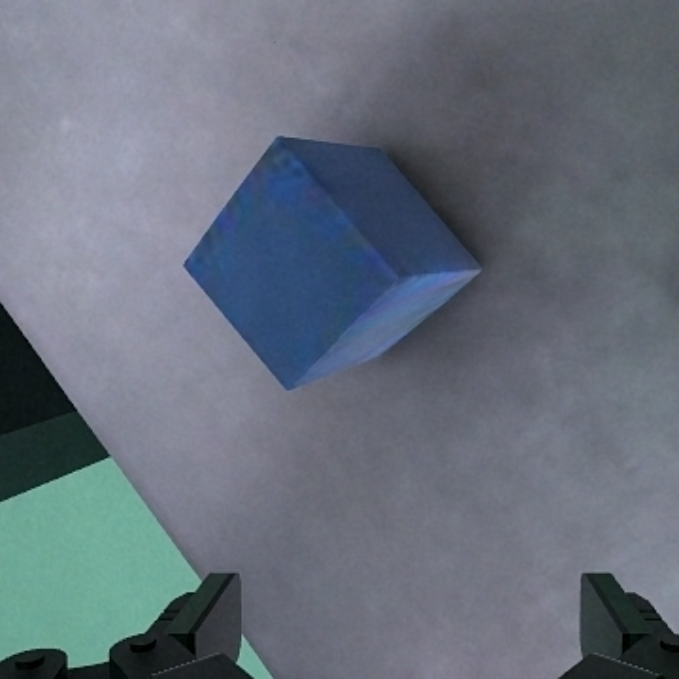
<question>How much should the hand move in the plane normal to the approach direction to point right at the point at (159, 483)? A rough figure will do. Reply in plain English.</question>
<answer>It's 0.15 m left and 0.03 m down.</answer>
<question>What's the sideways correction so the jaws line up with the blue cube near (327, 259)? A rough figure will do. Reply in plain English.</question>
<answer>It's 0.03 m left.</answer>
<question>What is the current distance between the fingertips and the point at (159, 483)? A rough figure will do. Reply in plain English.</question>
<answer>0.28 m.</answer>
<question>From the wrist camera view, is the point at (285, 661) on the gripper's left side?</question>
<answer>yep</answer>
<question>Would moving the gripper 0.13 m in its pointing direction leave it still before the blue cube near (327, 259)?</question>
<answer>nope</answer>
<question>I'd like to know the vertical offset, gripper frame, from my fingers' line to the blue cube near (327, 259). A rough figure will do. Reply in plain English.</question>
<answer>Target offset 0.09 m up.</answer>
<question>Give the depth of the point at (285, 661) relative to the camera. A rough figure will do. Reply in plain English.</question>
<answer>About 0.41 m.</answer>
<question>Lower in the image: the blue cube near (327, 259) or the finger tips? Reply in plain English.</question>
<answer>The finger tips are lower in the image.</answer>
